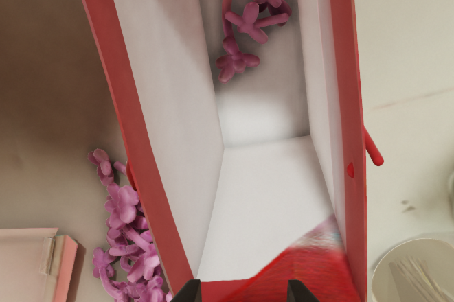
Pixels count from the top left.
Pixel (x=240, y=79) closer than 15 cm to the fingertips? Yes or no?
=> no
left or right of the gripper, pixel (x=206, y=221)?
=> left
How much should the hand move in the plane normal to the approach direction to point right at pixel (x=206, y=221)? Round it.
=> left 2 cm; down 5 cm
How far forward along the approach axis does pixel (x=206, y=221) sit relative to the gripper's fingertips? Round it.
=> 12 cm
